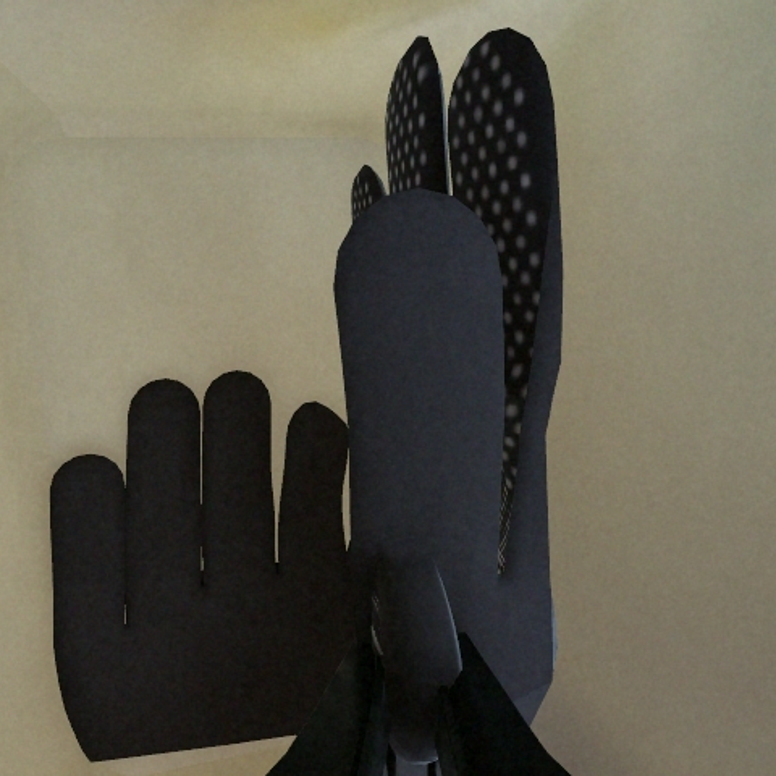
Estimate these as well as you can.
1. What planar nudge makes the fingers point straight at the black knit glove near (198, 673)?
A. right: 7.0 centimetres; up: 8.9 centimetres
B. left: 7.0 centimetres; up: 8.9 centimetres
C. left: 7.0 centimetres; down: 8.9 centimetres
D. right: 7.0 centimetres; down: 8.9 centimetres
C
